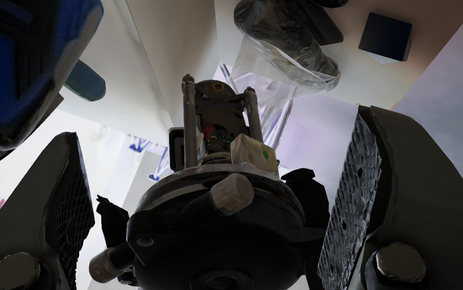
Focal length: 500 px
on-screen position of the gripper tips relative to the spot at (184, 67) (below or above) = Below
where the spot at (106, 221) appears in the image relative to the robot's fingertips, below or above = Below
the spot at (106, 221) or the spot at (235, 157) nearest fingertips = The spot at (235, 157)
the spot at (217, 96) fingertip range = 20 cm
